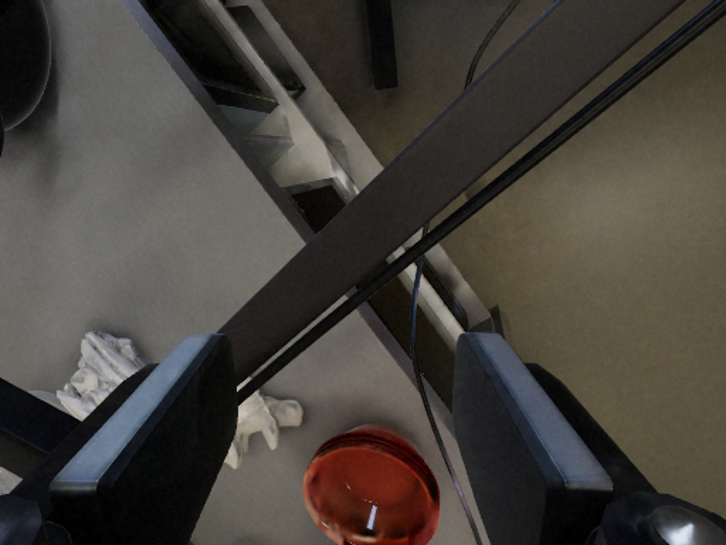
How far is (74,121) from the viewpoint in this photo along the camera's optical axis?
0.493 meters

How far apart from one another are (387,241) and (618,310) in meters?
1.413

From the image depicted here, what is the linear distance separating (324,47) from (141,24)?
0.942m

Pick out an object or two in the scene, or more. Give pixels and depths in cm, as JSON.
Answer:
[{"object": "red bowl", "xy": [392, 501], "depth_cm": 51.2}]

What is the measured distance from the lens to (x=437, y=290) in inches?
44.02

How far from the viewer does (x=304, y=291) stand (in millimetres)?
138

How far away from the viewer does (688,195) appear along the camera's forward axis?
1.152 meters

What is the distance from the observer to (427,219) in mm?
122

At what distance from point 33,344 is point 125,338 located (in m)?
0.186

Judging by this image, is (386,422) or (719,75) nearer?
(386,422)

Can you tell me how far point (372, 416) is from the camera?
511 millimetres

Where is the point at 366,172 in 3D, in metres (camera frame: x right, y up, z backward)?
(0.011, 0.300, -1.221)

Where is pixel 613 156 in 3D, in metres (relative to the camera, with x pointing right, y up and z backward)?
(0.721, 0.333, -1.170)

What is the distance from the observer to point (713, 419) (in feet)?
4.289

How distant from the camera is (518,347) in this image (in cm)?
139.4

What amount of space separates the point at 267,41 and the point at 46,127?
31.59 inches

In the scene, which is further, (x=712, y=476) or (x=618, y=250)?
(x=712, y=476)

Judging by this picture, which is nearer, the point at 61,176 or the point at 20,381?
the point at 61,176
